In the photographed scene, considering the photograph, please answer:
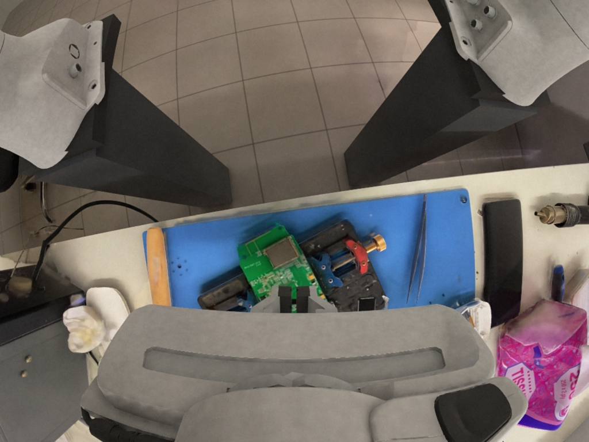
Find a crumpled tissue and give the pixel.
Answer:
[87, 328]

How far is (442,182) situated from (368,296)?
14.4 cm

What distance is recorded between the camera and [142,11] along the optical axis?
1020 millimetres

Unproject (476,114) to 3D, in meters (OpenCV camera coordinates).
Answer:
(0.256, -0.149, 0.284)

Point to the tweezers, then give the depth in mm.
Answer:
(422, 261), 237 mm

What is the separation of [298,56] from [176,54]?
0.61 metres

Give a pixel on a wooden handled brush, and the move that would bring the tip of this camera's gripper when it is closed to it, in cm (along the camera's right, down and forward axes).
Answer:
(158, 249), offset (-12.8, -2.8, 3.0)

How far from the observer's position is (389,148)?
1.906 feet

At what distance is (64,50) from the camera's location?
0.17m

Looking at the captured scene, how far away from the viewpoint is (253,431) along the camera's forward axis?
0.161 feet

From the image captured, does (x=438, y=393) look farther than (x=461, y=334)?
No

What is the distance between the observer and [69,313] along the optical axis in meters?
0.19

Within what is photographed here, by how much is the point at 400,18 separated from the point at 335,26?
0.41m

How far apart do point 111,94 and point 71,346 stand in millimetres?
324

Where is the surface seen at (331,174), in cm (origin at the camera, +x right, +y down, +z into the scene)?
(15.2, -19.0, 105.2)

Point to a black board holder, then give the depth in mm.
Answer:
(328,244), 233 mm

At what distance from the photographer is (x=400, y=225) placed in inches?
9.63

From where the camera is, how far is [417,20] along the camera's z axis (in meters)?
1.08

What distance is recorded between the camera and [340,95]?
105.6 centimetres

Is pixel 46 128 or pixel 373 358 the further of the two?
pixel 46 128

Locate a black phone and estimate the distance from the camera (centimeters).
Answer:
(507,243), 24.1 centimeters

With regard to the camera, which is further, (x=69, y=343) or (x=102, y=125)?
(x=102, y=125)
